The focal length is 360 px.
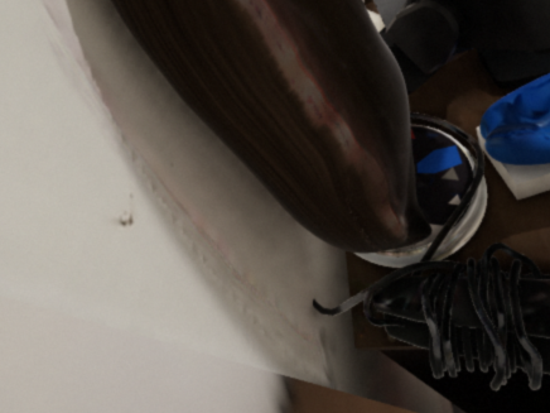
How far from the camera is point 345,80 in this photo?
0.588 feet

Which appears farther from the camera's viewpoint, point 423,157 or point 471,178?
point 423,157

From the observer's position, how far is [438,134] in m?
0.352

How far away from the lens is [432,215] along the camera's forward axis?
0.323 metres

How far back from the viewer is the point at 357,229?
244 mm

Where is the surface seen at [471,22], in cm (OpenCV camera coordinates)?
(13.5, -12.8, 23.3)

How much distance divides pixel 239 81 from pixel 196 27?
3.1 cm

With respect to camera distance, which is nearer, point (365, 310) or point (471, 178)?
point (365, 310)

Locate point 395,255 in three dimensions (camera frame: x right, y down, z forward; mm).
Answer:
(103, 38, 327)

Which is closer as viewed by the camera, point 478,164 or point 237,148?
point 237,148

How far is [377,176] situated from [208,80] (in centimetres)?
11.1

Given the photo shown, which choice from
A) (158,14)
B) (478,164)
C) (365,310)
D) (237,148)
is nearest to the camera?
(158,14)

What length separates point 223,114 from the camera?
0.574 ft

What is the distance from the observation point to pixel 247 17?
0.142 metres

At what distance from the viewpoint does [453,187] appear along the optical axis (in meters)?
0.324

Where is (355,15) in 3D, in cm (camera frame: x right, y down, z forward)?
(4.4, -10.7, 18.5)

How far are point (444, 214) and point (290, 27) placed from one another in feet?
0.763

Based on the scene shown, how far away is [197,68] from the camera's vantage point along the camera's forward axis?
158mm

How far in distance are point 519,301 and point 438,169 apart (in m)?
0.131

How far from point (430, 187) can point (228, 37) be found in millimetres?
253

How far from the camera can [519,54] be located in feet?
1.157

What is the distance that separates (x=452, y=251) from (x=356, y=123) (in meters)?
0.187

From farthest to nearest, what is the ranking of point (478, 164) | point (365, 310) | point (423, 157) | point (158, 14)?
1. point (423, 157)
2. point (478, 164)
3. point (365, 310)
4. point (158, 14)
